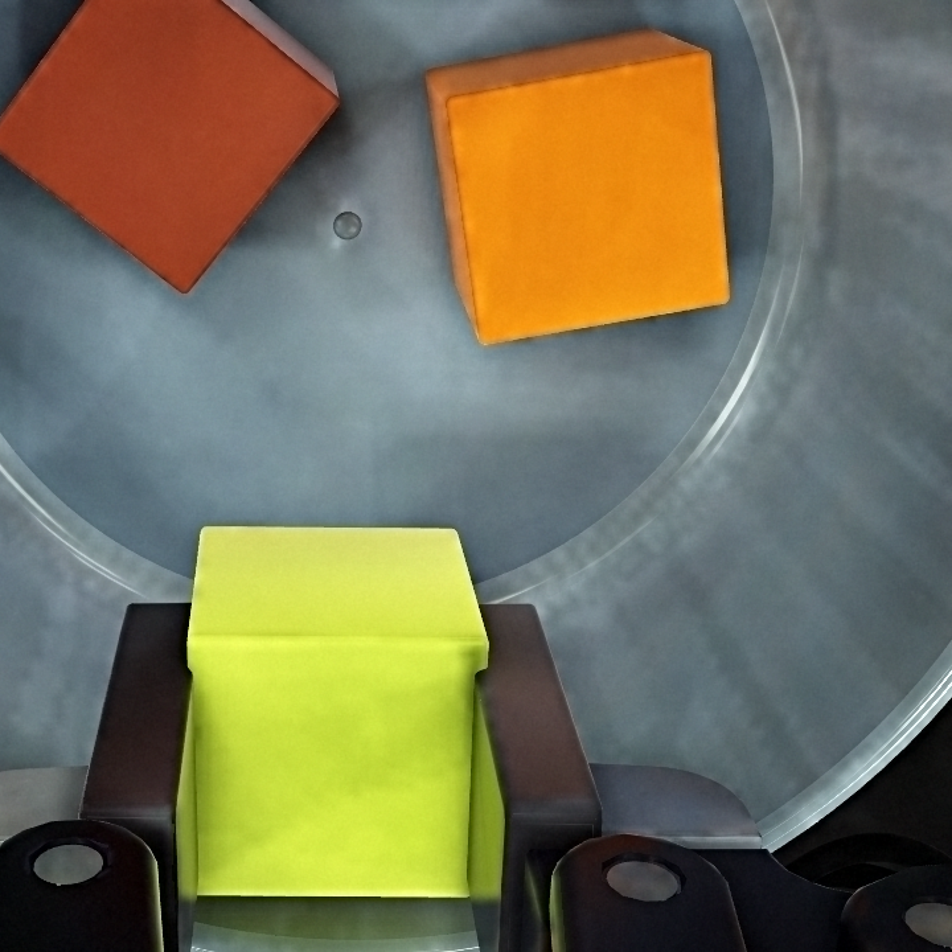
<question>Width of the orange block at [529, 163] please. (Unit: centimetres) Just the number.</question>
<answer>2.9</answer>
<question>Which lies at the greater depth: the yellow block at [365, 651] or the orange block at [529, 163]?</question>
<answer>orange block</answer>
